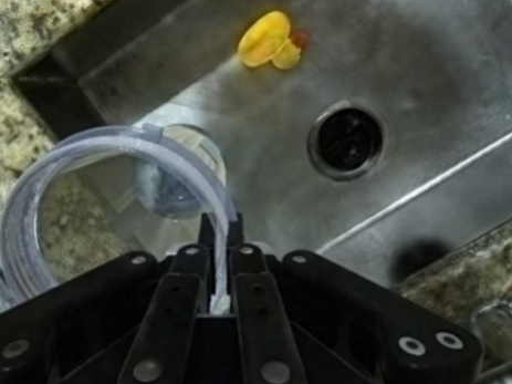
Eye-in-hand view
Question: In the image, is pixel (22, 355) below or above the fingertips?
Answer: below

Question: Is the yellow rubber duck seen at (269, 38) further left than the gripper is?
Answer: no

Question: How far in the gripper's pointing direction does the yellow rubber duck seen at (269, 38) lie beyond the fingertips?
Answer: approx. 25.8 centimeters

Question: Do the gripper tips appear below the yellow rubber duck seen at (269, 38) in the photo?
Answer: yes

